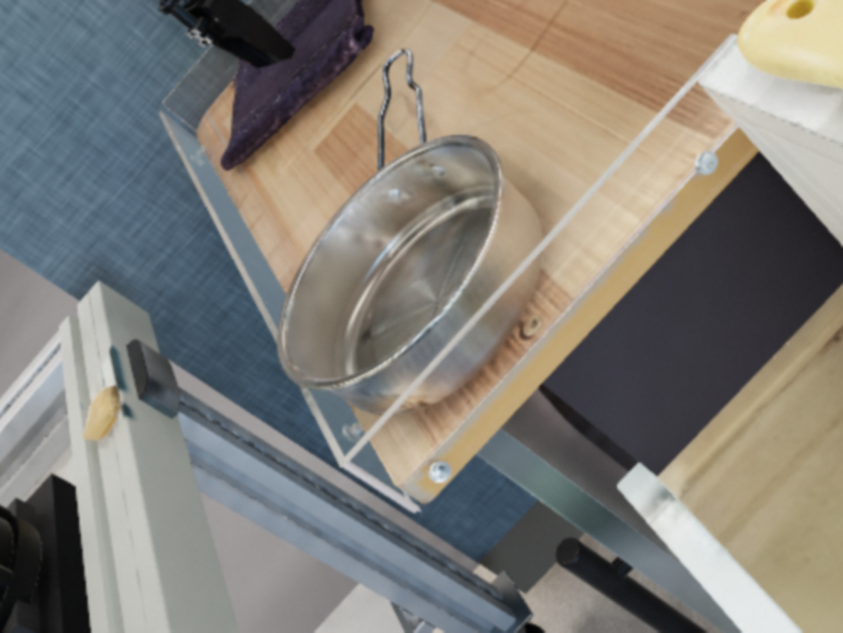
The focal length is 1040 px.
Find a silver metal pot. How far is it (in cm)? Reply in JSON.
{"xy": [425, 262], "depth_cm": 36.5}
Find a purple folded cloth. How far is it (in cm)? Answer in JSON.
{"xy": [329, 4], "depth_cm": 56.3}
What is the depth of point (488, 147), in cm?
32.3
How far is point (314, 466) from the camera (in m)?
1.280
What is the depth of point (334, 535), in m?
0.739
